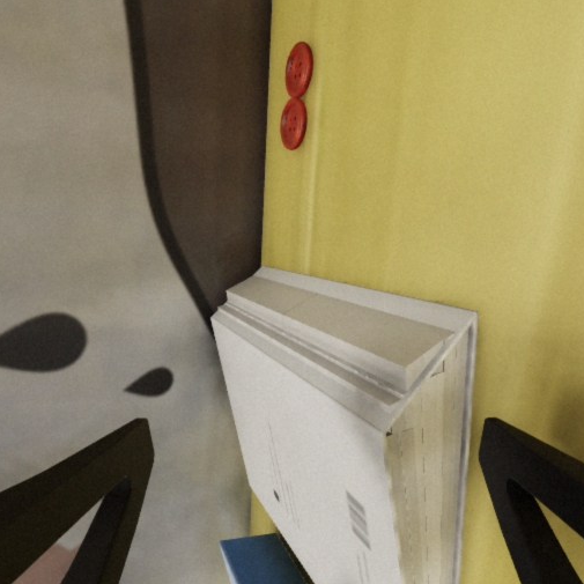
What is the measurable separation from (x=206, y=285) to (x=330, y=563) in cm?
18.2

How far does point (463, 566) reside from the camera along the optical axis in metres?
0.154

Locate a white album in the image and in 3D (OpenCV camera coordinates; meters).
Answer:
[379, 532], at (0.031, 0.084, 0.144)

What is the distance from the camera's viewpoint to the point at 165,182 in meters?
0.258

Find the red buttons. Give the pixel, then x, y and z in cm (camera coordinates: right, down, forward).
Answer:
(294,125), at (0.1, -9.8, 23.8)

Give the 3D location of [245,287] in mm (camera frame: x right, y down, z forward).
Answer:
(-31, -3, 275)

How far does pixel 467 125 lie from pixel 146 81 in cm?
18.6

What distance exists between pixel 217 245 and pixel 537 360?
214mm

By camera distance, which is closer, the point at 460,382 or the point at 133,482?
the point at 133,482

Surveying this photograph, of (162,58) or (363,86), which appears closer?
(363,86)

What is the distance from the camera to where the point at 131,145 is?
24.1 cm

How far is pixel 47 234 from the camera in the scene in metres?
0.228

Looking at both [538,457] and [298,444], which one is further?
[298,444]

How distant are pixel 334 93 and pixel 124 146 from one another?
0.125 m

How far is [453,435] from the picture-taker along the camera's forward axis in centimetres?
14.5

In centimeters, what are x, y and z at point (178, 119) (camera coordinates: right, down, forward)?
(-7.0, -10.6, 25.1)

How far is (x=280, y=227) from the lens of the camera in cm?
27.1

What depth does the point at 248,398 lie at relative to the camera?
254mm

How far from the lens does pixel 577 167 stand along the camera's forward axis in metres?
0.109

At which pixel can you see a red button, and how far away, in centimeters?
(300, 54), 22.7 centimeters
